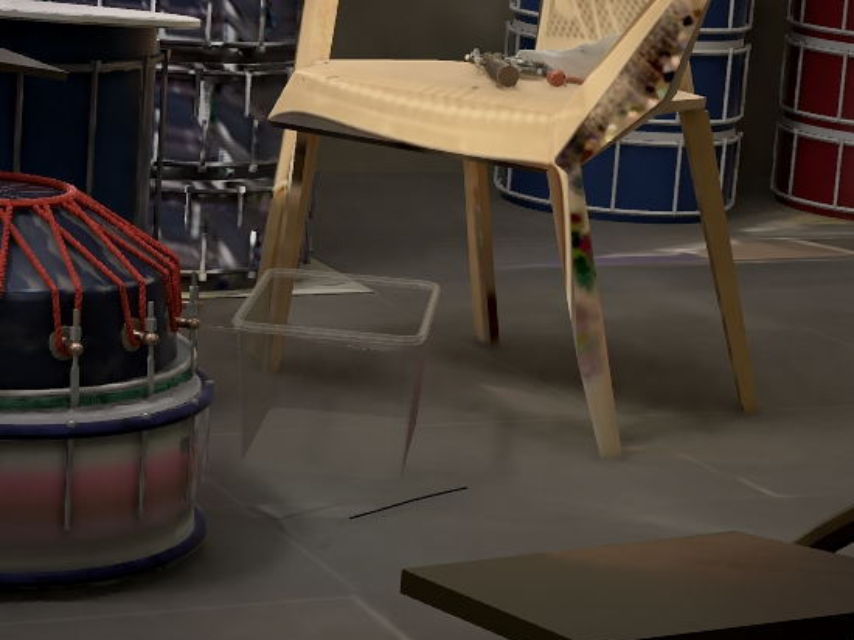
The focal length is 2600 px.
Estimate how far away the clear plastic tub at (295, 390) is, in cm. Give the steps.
Actual size: about 21.3 cm
Opposite edges: (239, 365), (422, 381)
Apparent size = sqrt((422 - 239)^2 + (381 - 365)^2) = 184 px
Distance from the camera = focal length * actual size / apparent size = 2600 * 21.3 / 184 = 301.0 cm
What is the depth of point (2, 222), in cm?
243.6
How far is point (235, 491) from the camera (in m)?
2.785
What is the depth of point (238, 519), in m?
2.683
